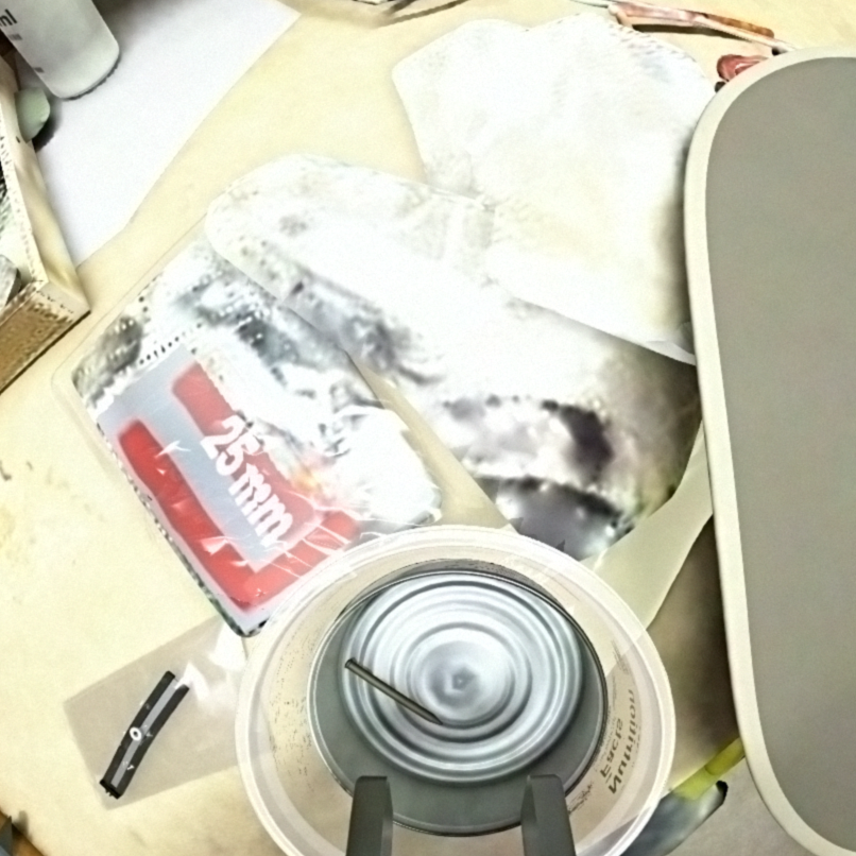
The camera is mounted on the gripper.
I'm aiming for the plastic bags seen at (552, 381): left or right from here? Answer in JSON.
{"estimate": "right"}
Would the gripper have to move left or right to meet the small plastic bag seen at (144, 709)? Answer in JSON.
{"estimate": "left"}
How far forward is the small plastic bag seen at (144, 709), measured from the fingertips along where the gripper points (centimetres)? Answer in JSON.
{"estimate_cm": 6.1}
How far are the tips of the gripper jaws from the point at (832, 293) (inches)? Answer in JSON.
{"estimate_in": 6.5}
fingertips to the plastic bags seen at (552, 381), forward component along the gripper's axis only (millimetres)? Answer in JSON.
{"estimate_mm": 113}
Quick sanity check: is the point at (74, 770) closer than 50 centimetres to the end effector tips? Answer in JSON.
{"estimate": true}
